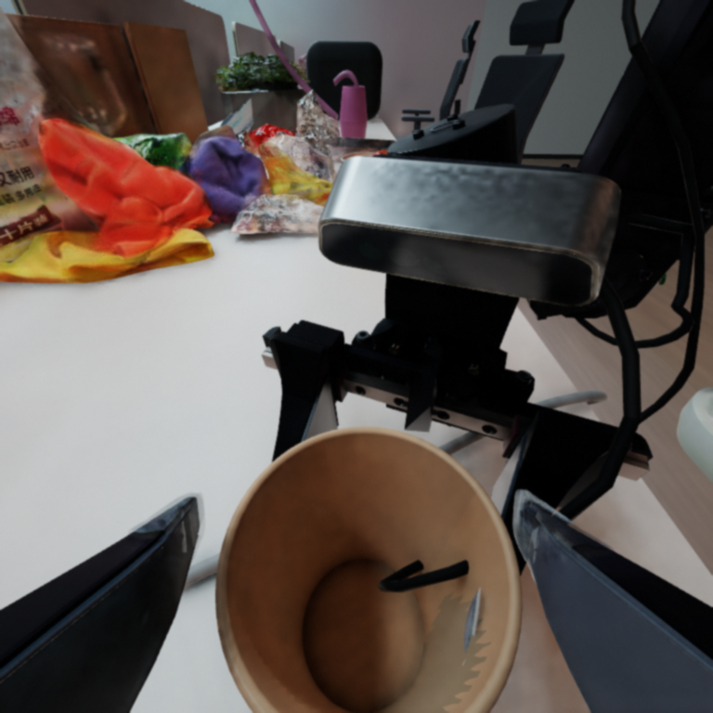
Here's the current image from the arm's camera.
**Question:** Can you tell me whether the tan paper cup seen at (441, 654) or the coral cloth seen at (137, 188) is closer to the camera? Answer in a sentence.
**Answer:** I'd say the tan paper cup.

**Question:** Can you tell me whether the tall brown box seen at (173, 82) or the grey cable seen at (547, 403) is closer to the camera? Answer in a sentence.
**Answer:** I'd say the grey cable.

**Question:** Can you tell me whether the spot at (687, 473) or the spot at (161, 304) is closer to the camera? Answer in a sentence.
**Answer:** I'd say the spot at (161, 304).

